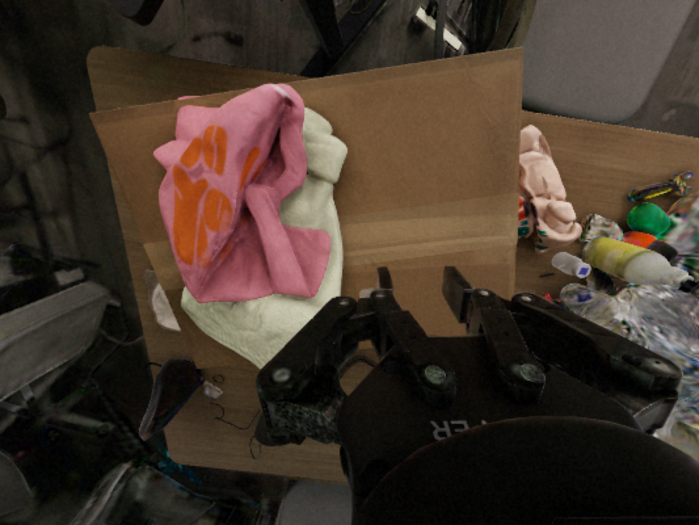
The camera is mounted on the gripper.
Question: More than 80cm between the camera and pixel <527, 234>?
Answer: nope

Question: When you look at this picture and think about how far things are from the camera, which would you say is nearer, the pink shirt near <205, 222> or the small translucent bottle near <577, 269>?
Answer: The pink shirt is nearer.

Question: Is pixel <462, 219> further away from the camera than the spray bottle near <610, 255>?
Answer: nope

